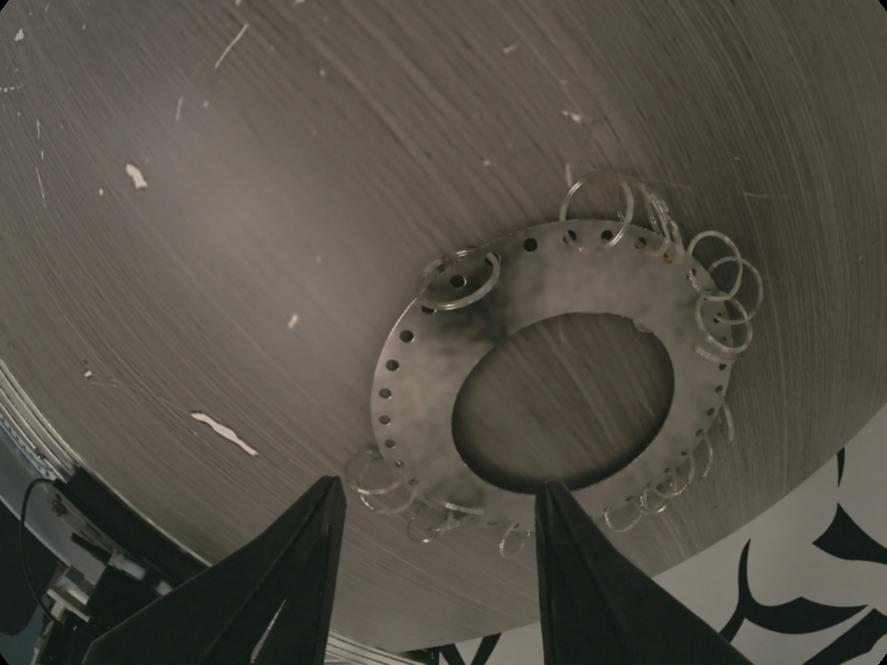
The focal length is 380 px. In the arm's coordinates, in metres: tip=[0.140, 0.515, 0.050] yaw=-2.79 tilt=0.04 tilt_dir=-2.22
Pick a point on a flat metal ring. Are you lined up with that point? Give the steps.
Flat metal ring: pixel (433, 453)
Going straight down, the gripper lands at: (442, 421)
Error right in the picture ≈ -0.003 m
Error up in the picture ≈ -0.016 m
Picture right, in the arm's axes = (cos(yaw), sin(yaw)) = (cos(-2.79), sin(-2.79)) = (-0.939, -0.344)
Picture up, in the arm's axes = (-sin(yaw), cos(yaw)) = (0.344, -0.939)
Move = error right × picture right + error up × picture up = -0.003 × (-0.939, -0.344) + (-0.016) × (0.344, -0.939) = (-0.003, 0.016) m
Target = tip + move = (0.140, 0.515) + (-0.003, 0.016) = (0.137, 0.531) m
Length of the move = √((-0.003)² + 0.016²) = 0.016 m
Lined up (within 0.02 m)? 0.016 < 0.02, so yes
